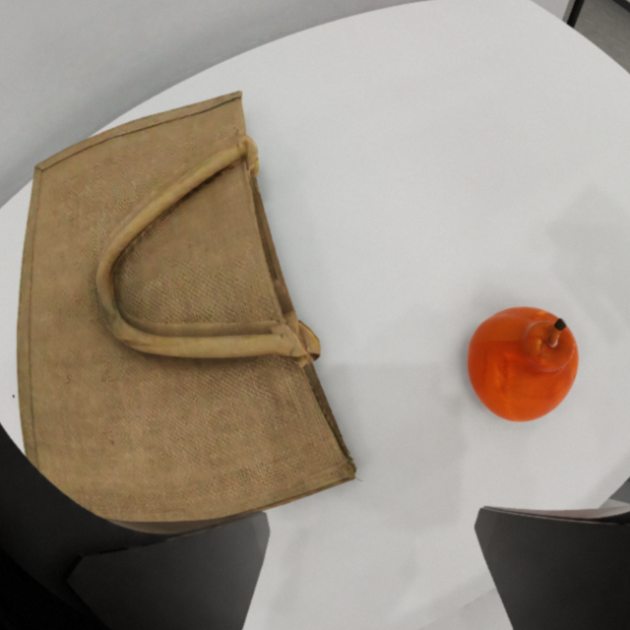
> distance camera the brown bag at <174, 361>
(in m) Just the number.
0.248
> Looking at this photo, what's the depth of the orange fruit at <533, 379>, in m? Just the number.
0.188
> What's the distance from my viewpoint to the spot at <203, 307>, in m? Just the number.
0.251
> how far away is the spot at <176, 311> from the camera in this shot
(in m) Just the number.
0.256
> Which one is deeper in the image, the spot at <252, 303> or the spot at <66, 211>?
spot at <66, 211>
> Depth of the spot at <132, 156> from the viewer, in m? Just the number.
0.307
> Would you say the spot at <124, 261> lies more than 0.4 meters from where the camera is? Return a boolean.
False
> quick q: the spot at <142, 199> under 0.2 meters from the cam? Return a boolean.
False
